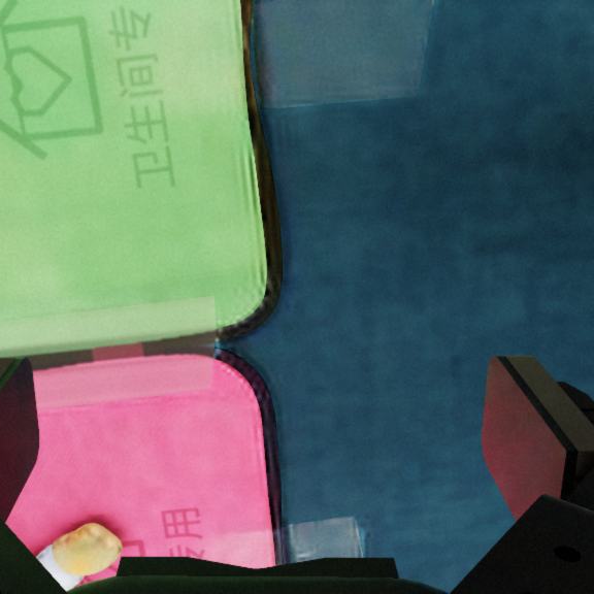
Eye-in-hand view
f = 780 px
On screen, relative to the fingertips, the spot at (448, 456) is lower.
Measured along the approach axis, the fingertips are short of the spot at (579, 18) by 27.6 cm.
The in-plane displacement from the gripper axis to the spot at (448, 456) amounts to 11.6 cm right and 17.4 cm down.
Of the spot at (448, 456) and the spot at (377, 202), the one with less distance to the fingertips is the spot at (377, 202).
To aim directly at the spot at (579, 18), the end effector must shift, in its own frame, up.
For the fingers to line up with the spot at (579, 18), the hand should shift 15.8 cm right.
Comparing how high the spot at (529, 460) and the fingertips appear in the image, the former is lower.
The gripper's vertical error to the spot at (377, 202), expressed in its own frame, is 1.9 cm down.
